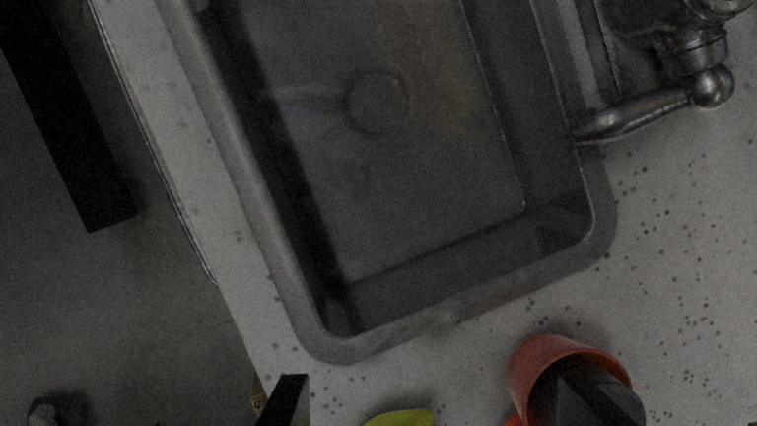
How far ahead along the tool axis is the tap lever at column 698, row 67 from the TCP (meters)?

Around 0.114 m

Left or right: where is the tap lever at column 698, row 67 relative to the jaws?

Right

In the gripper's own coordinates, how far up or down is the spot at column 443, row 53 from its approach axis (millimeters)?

Up: 132 mm

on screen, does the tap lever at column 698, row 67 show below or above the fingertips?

Above

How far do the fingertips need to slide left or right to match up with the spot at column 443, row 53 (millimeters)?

Right: 26 mm

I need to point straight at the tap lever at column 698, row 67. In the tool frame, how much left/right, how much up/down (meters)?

Right: 0.130 m, up: 0.106 m

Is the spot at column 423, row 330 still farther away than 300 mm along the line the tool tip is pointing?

No

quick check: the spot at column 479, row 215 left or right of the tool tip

Right

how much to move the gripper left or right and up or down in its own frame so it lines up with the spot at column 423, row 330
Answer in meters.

Right: 0.010 m, down: 0.026 m

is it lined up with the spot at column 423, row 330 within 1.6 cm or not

No

